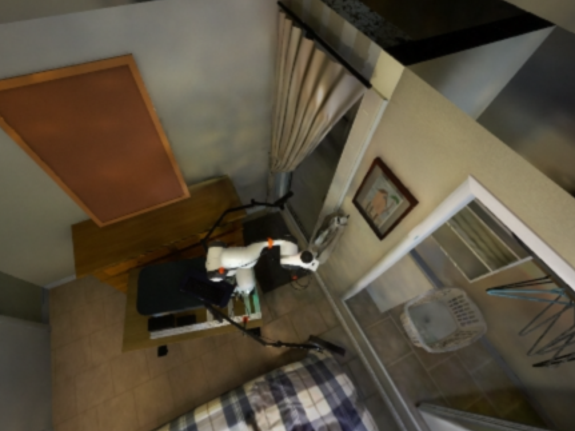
**Question:** What depth would a depth sensor at the camera report for the black container @ (167,294) (m)?
**Answer:** 1.70 m.

**Question:** What is the distance between the camera and the wooden furniture @ (158,252) (m)?
**Answer:** 2.05 m.

**Question:** Is the point at (428,82) located more distant from the camera compared to the point at (212,354)?
**Answer:** No.

**Question:** Say how far the pinboard @ (64,108) is from the wooden furniture @ (158,252). In m, please.
**Answer:** 1.18 m.

**Question:** What is the Euclidean distance between the point at (491,430) and the black container @ (167,294) (m)?
**Answer:** 1.98 m.

**Question:** What's the camera depth reading for the laundry basket @ (426,324) (m)?
**Answer:** 2.33 m.

